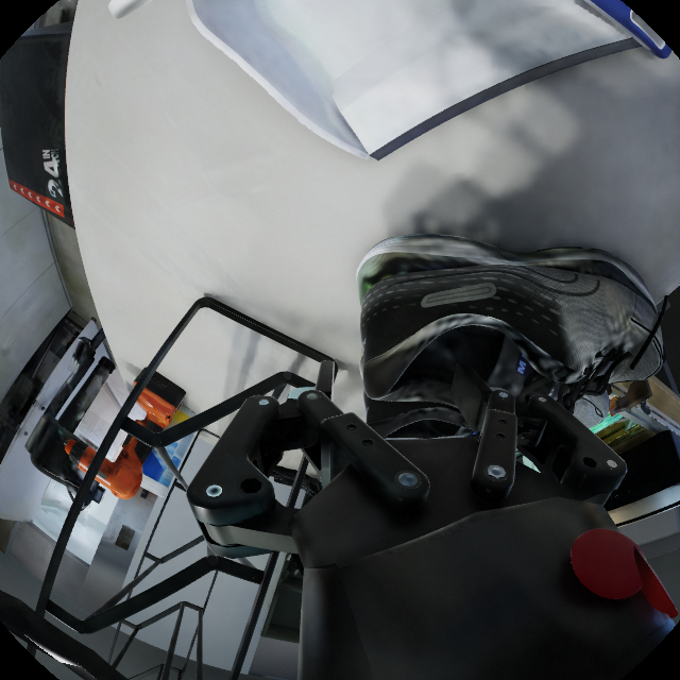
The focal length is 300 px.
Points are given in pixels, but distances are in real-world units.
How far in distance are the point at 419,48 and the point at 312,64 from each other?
6.4cm

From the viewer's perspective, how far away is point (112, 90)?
0.15 m

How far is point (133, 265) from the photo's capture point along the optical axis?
31.3 cm

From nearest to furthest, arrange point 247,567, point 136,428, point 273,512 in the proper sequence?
1. point 273,512
2. point 247,567
3. point 136,428

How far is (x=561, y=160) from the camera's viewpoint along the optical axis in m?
0.14

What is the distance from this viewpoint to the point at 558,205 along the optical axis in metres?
0.16

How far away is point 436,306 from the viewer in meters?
0.17

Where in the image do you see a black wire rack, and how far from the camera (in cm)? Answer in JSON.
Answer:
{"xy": [158, 444], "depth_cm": 22.3}

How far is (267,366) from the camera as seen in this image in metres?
0.40

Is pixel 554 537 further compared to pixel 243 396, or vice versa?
pixel 243 396

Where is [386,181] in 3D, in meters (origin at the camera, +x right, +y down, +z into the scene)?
(0.032, -0.108, 0.186)

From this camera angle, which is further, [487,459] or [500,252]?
[500,252]

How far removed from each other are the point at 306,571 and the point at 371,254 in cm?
20.3

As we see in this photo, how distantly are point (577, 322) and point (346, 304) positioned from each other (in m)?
0.19

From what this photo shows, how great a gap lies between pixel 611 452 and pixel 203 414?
0.958ft

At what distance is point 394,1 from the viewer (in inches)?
3.58

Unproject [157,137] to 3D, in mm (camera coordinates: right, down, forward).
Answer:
(-155, -173, 186)

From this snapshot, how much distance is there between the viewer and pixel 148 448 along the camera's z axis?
47.3 cm
